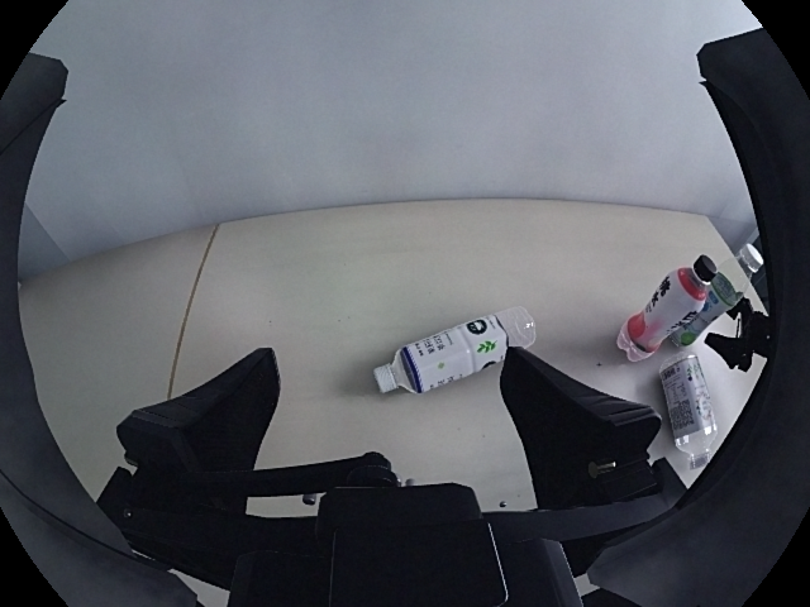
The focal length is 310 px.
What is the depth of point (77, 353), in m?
0.394
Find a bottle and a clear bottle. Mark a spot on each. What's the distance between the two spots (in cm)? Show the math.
Bottle: pixel (680, 388), depth ≈ 31.6 cm
Clear bottle: pixel (505, 331), depth ≈ 36.2 cm
Gap across the image ≈ 29.1 cm
Depth gap = 36.2 - 31.6 = 4.6 cm
Distance = sqrt(gap across the image^2 + depth gap^2) = sqrt(29.1^2 + 4.6^2) = 29.5 cm
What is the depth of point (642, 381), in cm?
37.6
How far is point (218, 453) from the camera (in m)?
0.071
